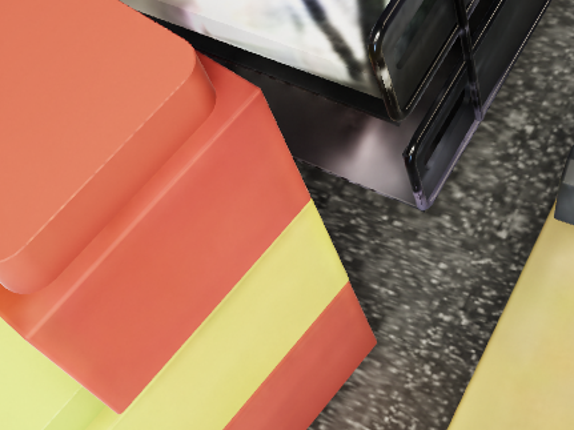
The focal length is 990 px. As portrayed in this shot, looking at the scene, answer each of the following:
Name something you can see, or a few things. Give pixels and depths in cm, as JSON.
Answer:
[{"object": "orange-red block", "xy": [63, 189], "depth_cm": 26.4}]

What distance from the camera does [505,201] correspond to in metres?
0.47

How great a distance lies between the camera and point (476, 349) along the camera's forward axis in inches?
17.44

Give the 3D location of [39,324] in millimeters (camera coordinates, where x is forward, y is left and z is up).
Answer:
(269, 67, -29)

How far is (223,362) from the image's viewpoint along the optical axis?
35.6 centimetres

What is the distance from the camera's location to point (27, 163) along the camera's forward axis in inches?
10.72

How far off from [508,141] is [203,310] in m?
0.22

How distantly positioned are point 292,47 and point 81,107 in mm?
153

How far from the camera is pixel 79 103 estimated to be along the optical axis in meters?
0.28

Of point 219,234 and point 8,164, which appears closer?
point 8,164

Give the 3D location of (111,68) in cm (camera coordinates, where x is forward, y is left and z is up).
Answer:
(28.2, 5.0, 4.2)

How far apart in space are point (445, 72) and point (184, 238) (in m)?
0.26

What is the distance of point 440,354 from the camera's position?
446mm

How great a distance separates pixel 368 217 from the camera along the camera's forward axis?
1.605 feet

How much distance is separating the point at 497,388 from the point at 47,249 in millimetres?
192

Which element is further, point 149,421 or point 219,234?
point 149,421

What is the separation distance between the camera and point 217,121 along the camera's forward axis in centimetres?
28.7
